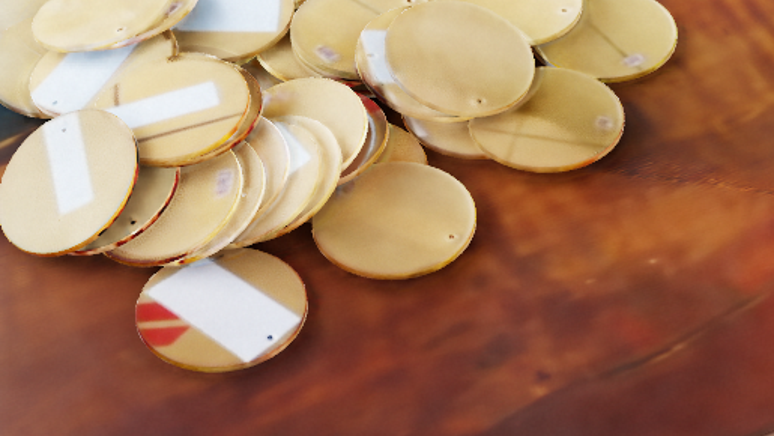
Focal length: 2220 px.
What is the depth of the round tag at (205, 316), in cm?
65.8
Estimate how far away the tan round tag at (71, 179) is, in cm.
69.0
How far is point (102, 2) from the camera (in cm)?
75.5
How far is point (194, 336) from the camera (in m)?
0.654
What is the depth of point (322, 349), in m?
0.653
